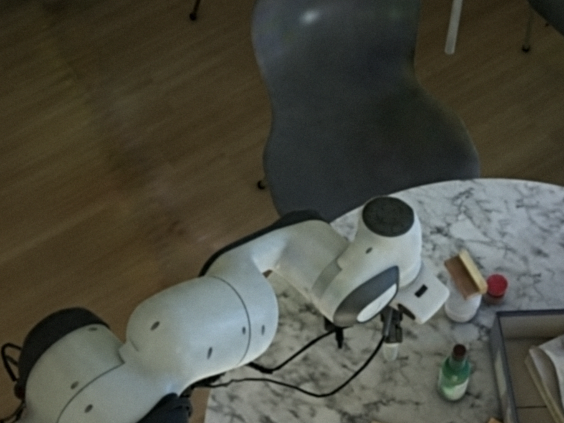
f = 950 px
distance camera to point 253,263: 3.8 ft.
lens-to-wooden block located at 465,256 distance: 5.2 ft.
farther target (point 546,1, point 502,324): Point 546,1.
the green bottle located at 459,372 z distance from camera: 5.1 ft.
farther from lens, point 282,256 or point 301,65: Point 301,65.
point 341,129 depth estimate: 7.8 ft.
point 323,372 z-depth: 5.5 ft.
